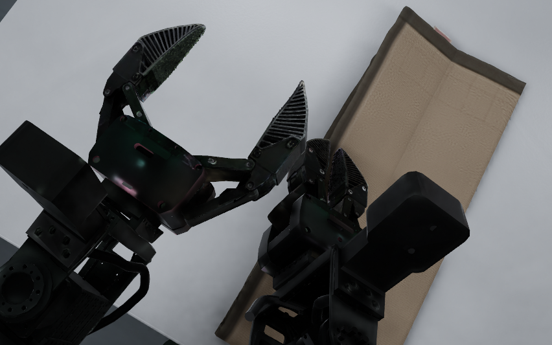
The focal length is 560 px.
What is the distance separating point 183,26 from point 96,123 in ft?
0.84

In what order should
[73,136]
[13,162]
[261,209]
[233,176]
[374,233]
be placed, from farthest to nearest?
[73,136] > [261,209] > [233,176] > [374,233] > [13,162]

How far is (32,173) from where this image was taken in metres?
0.28

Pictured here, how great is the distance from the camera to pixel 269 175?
0.39m

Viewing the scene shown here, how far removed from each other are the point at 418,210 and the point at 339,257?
0.212 feet

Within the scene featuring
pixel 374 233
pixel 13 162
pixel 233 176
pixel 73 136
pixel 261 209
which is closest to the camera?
pixel 13 162

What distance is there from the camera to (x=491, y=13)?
2.213 ft

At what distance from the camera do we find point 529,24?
2.188 ft

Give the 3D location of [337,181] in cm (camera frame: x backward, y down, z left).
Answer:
(-53.1, 0.9, -5.8)

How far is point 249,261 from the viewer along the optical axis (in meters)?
0.59

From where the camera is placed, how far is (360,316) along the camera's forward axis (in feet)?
1.16

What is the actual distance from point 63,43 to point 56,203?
1.577ft

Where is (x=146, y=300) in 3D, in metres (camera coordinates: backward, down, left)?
(-0.584, 0.135, 0.137)

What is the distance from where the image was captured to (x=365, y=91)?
0.60 meters

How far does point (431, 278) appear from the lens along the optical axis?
0.57m

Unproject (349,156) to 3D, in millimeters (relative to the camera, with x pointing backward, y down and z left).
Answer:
(-559, -16, -73)

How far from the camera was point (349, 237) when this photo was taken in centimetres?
43.7

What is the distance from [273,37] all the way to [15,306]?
0.45 m

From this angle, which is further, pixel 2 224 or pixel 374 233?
pixel 2 224

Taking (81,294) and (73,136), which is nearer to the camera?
(81,294)

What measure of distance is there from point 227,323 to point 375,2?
0.42 metres

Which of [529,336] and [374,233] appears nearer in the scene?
[374,233]

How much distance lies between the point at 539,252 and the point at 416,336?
0.15 metres
